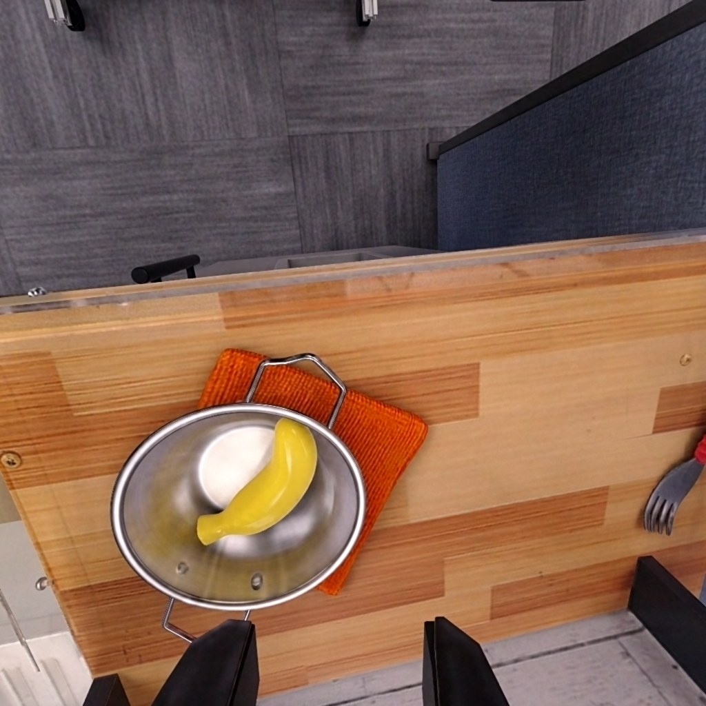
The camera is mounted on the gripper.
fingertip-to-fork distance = 253 millimetres
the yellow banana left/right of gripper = left
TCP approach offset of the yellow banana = 71 millimetres
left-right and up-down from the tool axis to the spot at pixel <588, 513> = right: 148 millimetres, then down: 69 millimetres
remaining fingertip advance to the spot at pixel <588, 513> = 131 millimetres
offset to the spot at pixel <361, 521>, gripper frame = right: 7 millimetres, then down: 24 millimetres, then forward: 72 millimetres
